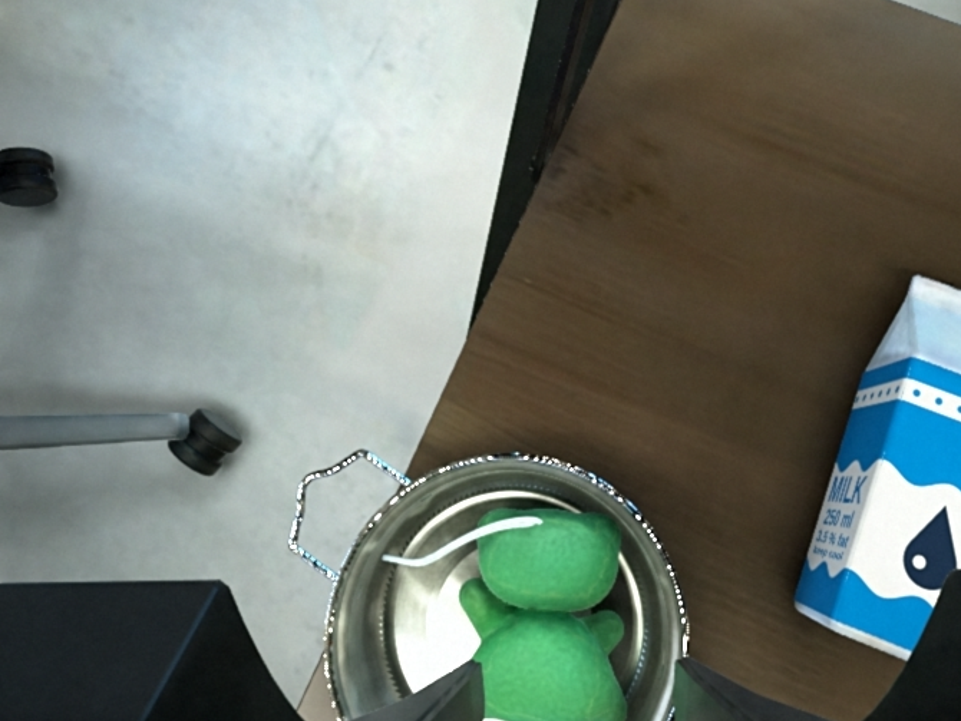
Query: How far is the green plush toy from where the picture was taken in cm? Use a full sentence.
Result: Seen from the camera, the green plush toy lies at a depth of 23.1 centimeters.
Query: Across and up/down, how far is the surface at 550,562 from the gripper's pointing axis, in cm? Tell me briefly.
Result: Go 0.6 centimeters left and 3.8 centimeters down.
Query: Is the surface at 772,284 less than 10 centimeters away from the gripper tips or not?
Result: no
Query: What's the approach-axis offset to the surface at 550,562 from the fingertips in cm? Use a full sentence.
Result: Only counting the approach direction, the surface at 550,562 is forward of the fingertip plane by 6.8 centimeters.
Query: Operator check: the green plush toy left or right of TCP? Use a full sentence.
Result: For alignment with the green plush toy, the direction of travel is left.
